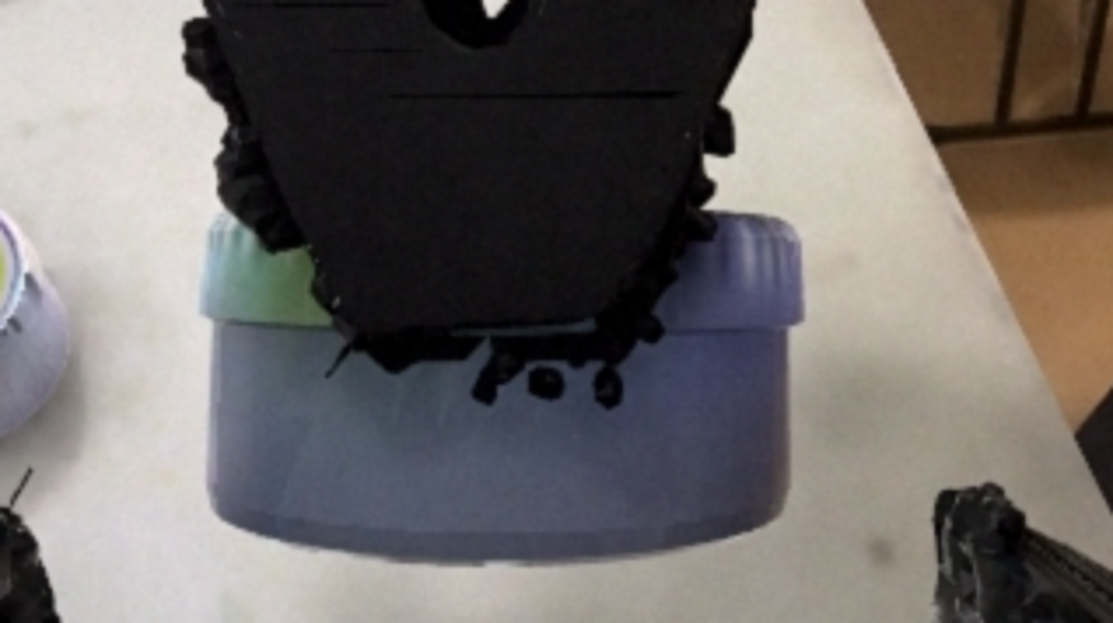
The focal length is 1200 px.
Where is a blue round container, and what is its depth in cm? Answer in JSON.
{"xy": [428, 488], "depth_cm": 6.2}
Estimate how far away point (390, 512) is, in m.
0.06
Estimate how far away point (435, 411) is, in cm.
6.2
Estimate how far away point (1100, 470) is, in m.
0.73
